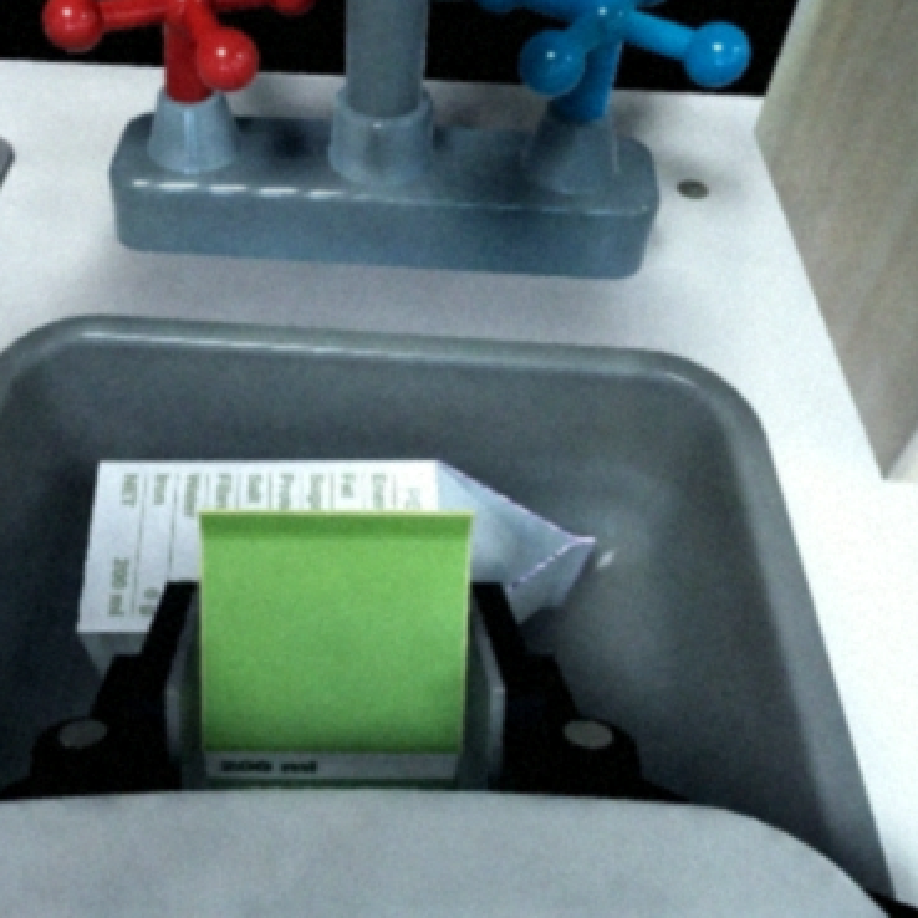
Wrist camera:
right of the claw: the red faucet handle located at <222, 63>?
no
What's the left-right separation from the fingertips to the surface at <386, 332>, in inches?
0.5 in right
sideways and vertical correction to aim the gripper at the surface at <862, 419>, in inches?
4.3 in right, 1.3 in up
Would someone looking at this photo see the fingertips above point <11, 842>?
yes
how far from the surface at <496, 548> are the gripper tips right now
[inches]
about 2.1 in
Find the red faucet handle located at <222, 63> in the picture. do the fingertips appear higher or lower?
lower
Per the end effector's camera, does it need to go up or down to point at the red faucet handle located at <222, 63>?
up
